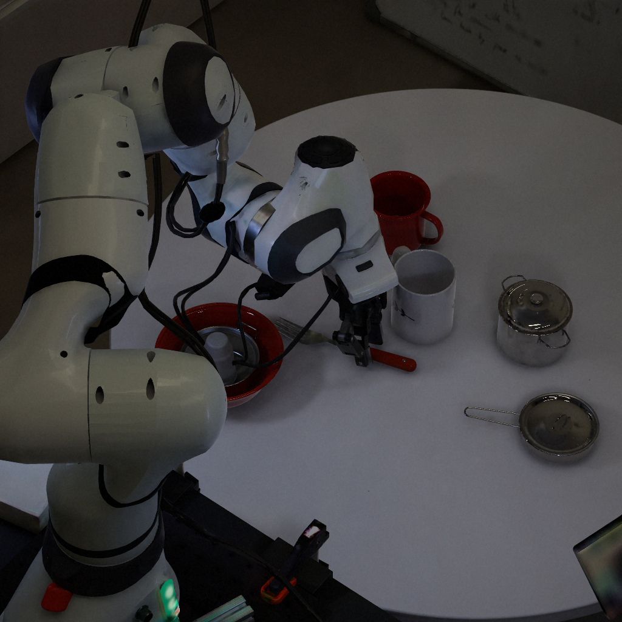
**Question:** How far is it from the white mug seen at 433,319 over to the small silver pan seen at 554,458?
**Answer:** 0.25 metres

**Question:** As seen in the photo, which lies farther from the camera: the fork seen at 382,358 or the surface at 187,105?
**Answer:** The fork seen at 382,358

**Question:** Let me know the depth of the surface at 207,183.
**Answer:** 2.39 metres

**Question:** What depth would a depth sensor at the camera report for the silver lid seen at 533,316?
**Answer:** 2.59 metres

